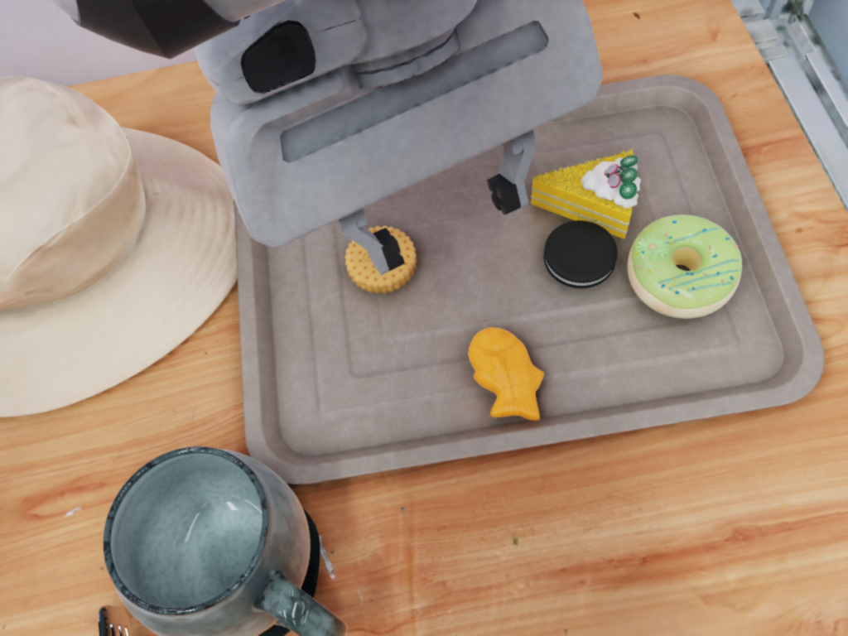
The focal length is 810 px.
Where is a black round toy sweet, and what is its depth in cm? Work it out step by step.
Position in the image: (566, 253)
Opposite edges: (543, 254), (617, 254)
Size in pixels = 617 - 543 = 74 px
Actual size: about 4.8 cm
Distance from the camera = focal length * actual size / size in pixels = 810 * 4.8 / 74 = 52.5 cm
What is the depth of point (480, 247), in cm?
54.6
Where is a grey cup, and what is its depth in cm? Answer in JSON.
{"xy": [195, 569], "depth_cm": 45.5}
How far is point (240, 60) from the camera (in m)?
0.334
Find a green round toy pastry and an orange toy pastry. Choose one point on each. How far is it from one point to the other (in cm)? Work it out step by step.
Green round toy pastry: pixel (679, 295), depth: about 48.8 cm
Orange toy pastry: pixel (509, 375), depth: about 48.6 cm
Offset across the image: about 11.4 cm
Depth offset = 48.8 - 48.6 = 0.2 cm
Total distance = sqrt(offset across the image^2 + depth offset^2) = sqrt(11.4^2 + 0.2^2) = 11.4 cm
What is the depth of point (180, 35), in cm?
23.8
